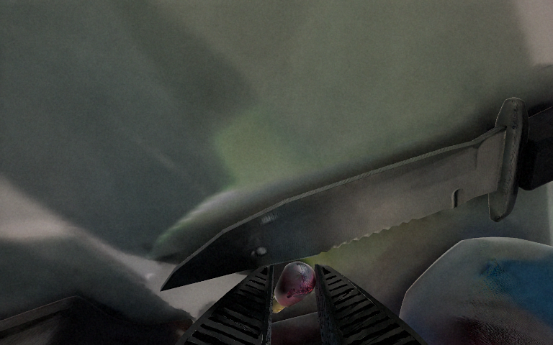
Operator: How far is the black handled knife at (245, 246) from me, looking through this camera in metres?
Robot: 0.118 m
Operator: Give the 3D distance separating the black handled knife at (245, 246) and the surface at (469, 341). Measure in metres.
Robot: 0.083 m
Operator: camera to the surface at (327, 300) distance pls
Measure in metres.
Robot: 0.113 m
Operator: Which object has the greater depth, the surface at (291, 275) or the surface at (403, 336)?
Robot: the surface at (291, 275)
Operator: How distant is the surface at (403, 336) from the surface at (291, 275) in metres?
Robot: 0.041 m
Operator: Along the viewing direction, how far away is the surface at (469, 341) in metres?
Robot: 0.115 m
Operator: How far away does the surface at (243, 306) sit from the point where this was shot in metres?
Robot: 0.111 m
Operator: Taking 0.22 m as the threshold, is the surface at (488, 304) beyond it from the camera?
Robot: no
